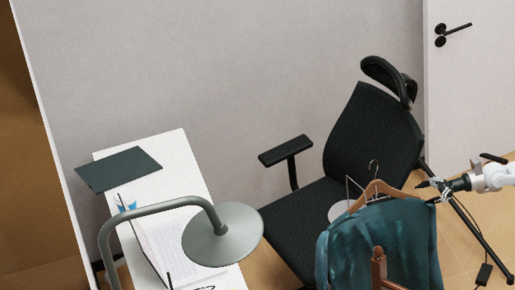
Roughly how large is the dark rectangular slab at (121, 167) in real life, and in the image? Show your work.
True size ≈ 29.6 cm
Opposite edges: (84, 182), (151, 157)
Apparent size = sqrt((151 - 84)^2 + (182 - 157)^2) = 72 px
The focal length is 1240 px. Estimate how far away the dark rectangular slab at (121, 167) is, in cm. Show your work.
Distance from the camera = focal length * true size / apparent size = 1240 * 29.6 / 72 = 509.8 cm
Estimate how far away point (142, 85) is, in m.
5.182
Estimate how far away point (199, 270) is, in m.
4.711
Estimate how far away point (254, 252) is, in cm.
580.6
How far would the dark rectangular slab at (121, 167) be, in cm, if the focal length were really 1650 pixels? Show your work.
Distance from the camera = focal length * true size / apparent size = 1650 * 29.6 / 72 = 678.3 cm
